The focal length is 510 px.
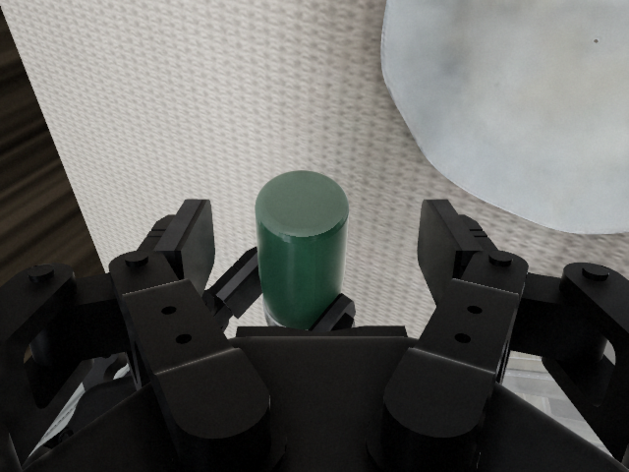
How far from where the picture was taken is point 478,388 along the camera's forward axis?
6.5 centimetres

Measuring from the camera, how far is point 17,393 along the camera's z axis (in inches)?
3.54

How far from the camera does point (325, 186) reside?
0.196 m

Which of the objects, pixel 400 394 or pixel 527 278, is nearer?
pixel 400 394

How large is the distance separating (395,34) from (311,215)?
148 millimetres

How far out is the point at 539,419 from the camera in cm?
7.2

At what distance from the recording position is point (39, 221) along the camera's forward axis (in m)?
0.909

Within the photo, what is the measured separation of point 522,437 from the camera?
69 mm

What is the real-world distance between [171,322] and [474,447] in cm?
4.9

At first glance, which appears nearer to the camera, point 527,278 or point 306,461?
point 306,461

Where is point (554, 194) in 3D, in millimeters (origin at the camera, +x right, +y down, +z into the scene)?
(140, -24, 295)

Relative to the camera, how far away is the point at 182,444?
0.199 ft

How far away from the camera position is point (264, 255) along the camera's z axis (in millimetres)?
200

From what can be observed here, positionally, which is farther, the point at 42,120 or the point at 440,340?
the point at 42,120

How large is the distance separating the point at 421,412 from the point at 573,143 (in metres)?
0.263

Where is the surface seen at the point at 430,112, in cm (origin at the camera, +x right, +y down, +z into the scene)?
(6.9, -7.3, 30.1)
